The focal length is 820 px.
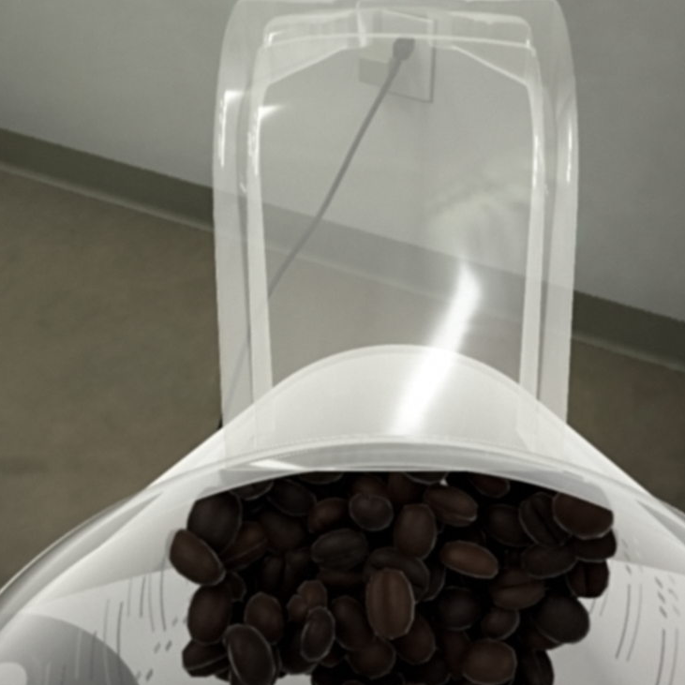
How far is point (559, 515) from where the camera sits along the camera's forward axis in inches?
4.55

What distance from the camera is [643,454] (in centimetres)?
120.1

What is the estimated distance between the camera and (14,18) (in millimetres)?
1369

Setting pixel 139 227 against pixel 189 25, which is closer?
pixel 189 25

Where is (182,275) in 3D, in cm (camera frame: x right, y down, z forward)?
(-27.8, -11.5, 147.0)

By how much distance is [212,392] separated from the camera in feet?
4.281

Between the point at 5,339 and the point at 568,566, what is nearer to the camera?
the point at 568,566

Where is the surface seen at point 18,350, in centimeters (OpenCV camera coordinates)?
(-52.2, 1.6, 137.3)

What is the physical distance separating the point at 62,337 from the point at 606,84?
92.6 cm

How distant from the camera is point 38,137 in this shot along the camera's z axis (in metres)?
1.567

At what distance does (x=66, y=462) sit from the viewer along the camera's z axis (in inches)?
48.53

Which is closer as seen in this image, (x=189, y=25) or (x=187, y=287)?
(x=189, y=25)

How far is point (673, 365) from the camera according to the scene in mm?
1299

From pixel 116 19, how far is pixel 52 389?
0.572m

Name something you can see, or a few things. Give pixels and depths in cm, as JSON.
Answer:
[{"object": "dark beans", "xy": [430, 509], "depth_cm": 12.5}]

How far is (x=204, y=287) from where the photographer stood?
1451 mm

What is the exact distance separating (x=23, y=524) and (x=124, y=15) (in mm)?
755

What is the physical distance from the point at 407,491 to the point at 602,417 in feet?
3.907
